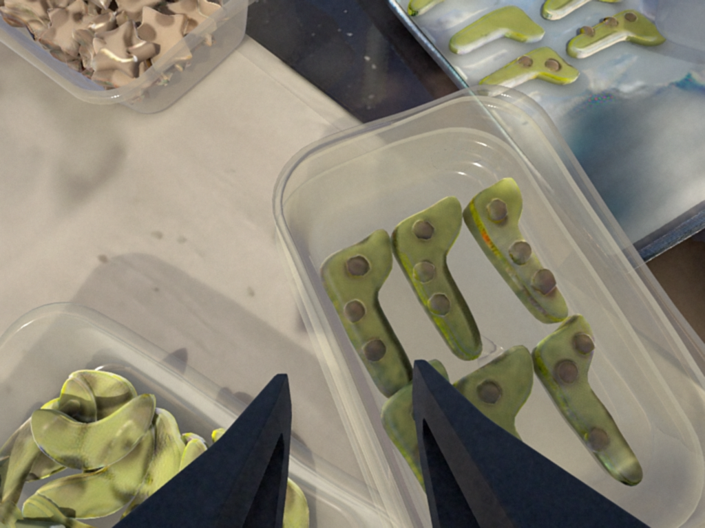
Along the gripper's forward direction, how far do the fingertips have left to the star cookie located at (129, 46)?

183 millimetres

Approach-axis distance from fingertips to the clear box located at (200, 45), please.

186 millimetres

How far are the tips of the gripper jaws from the spotted green boot-shaped slab located at (425, 249)?

86 millimetres

Forward distance along the gripper's axis, fingertips to the green cookie located at (588, 38)?

248 millimetres

